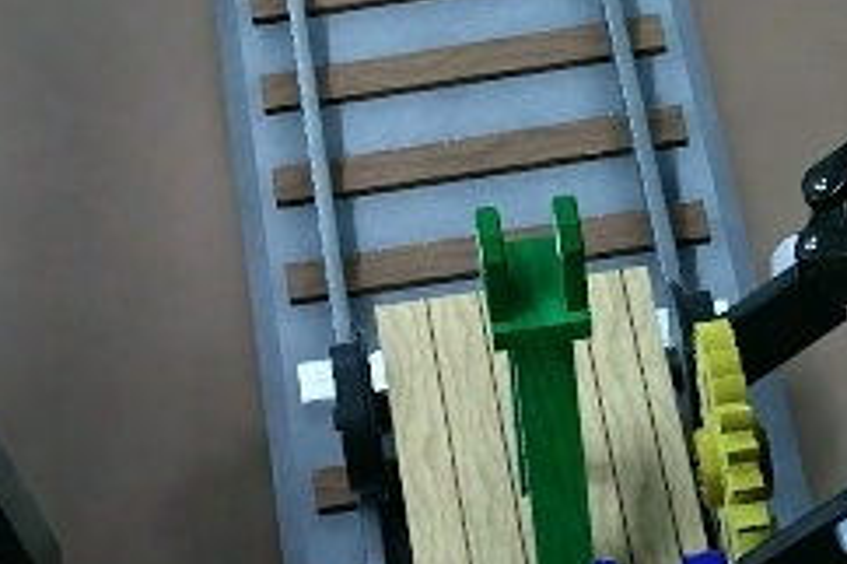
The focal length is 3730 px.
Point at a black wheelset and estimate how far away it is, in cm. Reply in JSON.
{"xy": [358, 429], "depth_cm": 111.9}
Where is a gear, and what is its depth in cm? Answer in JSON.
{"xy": [740, 453], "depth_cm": 93.7}
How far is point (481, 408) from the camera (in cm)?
111.9
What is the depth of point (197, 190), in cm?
127.6
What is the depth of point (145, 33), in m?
1.328
